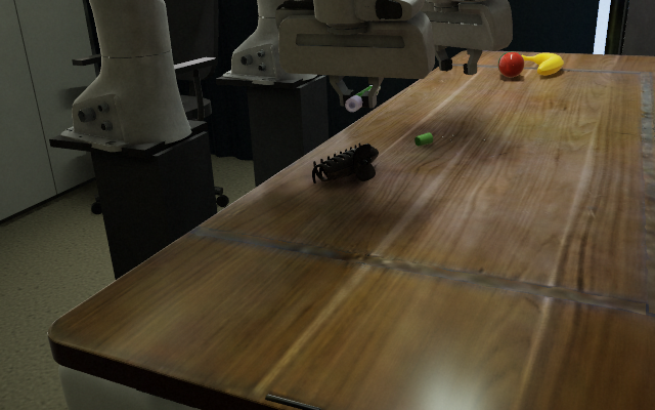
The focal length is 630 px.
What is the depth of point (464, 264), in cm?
62.9
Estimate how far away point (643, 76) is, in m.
1.38
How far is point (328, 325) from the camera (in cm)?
54.1
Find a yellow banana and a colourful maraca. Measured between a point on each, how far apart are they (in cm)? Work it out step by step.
Yellow banana: at (550, 66), depth ≈ 139.6 cm
Colourful maraca: at (514, 65), depth ≈ 137.5 cm
Gap in the image plane ≈ 8.5 cm
Depth gap = 139.6 - 137.5 = 2.1 cm
Straight-line distance = sqrt(gap in the image plane^2 + depth gap^2) = sqrt(8.5^2 + 2.1^2) = 8.8 cm
